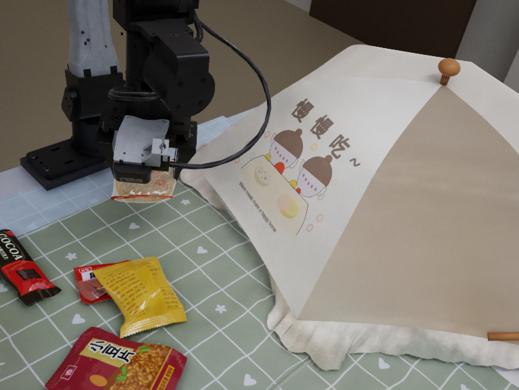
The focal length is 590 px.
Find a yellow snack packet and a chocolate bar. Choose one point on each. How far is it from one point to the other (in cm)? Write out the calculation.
Yellow snack packet: at (139, 295), depth ≈ 70.4 cm
Chocolate bar: at (13, 272), depth ≈ 73.1 cm
Offset across the image ≈ 16.5 cm
Depth offset = 73.1 - 70.4 = 2.7 cm
Straight-line distance = √(offset across the image² + depth offset²) = √(16.5² + 2.7²) = 16.7 cm
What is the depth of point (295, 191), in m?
0.799
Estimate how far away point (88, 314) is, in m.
0.718
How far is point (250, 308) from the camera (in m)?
0.761
